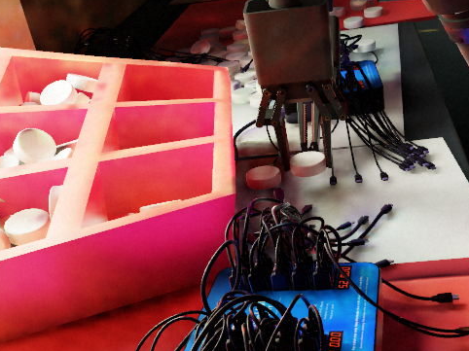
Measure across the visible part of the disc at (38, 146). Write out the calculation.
Real span ≈ 5.1 cm
Edges: (13, 146), (56, 146)
Span in pixels = 56 - 13 = 43 px
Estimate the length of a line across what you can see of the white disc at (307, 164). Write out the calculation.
Real span ≈ 4.7 cm
Edges: (290, 164), (325, 164)
Span in pixels = 325 - 290 = 35 px
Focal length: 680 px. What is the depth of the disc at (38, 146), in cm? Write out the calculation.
Depth = focal length · real span / span in pixels = 680 · 5.1 / 43 = 80.7 cm
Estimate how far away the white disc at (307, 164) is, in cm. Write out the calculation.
Depth = focal length · real span / span in pixels = 680 · 4.7 / 35 = 91.3 cm
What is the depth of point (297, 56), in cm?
80.3
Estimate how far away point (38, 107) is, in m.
0.882
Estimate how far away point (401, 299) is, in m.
0.681
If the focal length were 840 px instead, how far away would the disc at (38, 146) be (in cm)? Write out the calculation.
Depth = focal length · real span / span in pixels = 840 · 5.1 / 43 = 99.6 cm
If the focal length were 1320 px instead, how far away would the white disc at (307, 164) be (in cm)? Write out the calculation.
Depth = focal length · real span / span in pixels = 1320 · 4.7 / 35 = 177.3 cm
